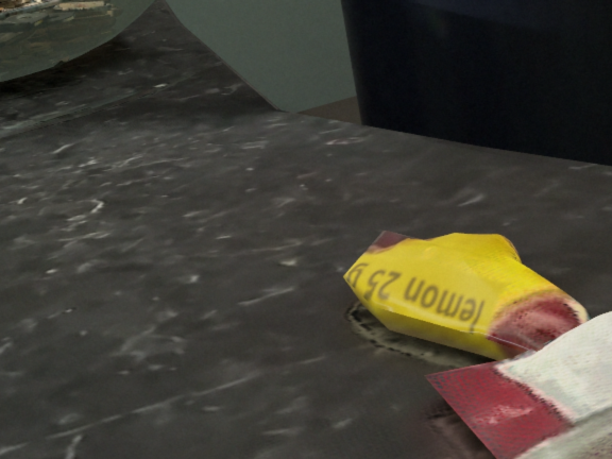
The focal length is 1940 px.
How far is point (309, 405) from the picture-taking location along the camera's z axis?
32.2 centimetres

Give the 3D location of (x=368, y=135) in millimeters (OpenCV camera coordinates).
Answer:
(16, -24, 491)

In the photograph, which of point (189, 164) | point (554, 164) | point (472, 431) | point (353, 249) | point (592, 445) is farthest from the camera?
point (189, 164)

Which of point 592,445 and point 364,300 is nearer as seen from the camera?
point 592,445

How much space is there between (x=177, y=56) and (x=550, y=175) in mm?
216

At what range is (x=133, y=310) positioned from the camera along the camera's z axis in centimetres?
38.4

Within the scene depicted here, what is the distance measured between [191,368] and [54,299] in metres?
0.061

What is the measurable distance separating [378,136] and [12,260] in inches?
4.15

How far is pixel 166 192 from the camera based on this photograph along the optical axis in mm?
468

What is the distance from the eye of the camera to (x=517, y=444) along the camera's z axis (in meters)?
0.280

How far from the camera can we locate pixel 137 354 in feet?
1.180

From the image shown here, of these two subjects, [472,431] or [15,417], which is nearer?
[472,431]

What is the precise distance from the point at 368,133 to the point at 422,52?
0.341 m

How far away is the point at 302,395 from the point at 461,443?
39mm

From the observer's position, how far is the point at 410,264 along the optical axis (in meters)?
0.357

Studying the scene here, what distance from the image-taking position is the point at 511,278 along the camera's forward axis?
0.338 m

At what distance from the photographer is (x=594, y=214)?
395 millimetres

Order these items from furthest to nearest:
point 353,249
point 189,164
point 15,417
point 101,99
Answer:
1. point 101,99
2. point 189,164
3. point 353,249
4. point 15,417

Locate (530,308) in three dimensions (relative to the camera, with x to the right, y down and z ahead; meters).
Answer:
(0.038, 0.013, 0.325)

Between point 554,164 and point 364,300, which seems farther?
point 554,164

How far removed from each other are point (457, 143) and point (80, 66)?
193 millimetres

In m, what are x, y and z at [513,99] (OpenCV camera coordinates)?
(0.088, -0.055, 0.817)

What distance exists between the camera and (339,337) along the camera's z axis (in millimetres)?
351
